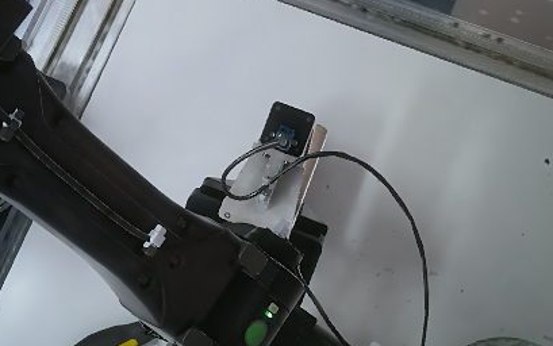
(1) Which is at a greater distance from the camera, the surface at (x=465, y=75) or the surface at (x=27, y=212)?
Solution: The surface at (x=465, y=75).
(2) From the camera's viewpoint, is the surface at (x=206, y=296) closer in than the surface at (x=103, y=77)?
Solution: Yep.
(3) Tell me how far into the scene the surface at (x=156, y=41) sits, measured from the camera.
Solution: 89 centimeters.
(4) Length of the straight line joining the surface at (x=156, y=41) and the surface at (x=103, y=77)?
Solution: 6 centimeters.
